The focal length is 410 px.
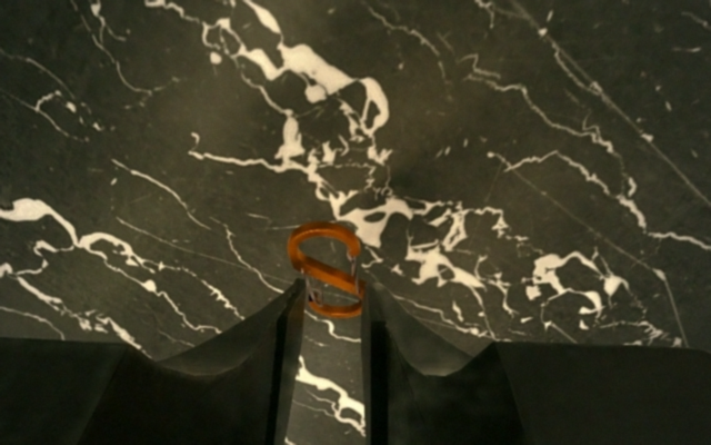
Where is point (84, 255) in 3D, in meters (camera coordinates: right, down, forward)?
(-0.142, 0.017, 0.214)

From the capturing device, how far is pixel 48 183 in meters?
0.200

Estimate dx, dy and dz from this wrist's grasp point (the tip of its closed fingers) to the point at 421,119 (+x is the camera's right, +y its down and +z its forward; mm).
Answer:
(33, -60, 25)

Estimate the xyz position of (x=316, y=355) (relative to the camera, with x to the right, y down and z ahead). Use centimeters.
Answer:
(-2.1, 7.2, 22.2)

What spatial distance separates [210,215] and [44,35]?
0.330 ft

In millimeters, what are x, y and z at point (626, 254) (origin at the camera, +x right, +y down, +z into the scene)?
(119, 14, 180)

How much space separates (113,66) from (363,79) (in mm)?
107

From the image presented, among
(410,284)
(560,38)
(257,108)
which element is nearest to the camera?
(560,38)

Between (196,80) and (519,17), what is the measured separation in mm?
130

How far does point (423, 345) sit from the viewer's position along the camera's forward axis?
8.7 centimetres

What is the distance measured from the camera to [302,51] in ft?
0.536

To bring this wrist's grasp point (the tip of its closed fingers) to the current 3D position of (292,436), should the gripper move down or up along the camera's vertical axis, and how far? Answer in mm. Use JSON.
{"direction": "down", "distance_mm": 112}

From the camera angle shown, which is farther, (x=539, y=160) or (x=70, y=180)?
(x=70, y=180)

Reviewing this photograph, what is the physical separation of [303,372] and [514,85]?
17.8 cm

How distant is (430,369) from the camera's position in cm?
6.8

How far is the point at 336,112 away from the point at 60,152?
134 millimetres

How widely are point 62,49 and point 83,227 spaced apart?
84 millimetres

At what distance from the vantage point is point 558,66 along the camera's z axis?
155mm

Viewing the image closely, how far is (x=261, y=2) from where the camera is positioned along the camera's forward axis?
0.519 feet

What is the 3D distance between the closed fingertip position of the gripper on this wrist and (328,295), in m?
0.067

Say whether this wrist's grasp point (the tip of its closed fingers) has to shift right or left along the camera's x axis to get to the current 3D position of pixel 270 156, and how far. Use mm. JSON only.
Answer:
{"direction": "left", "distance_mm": 32}

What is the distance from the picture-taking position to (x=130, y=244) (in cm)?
20.8

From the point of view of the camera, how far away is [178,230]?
202mm

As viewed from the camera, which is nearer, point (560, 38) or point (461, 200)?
point (560, 38)

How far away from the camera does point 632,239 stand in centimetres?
17.7

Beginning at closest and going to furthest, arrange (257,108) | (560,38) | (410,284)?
(560,38), (257,108), (410,284)

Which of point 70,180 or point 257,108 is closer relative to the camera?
point 257,108
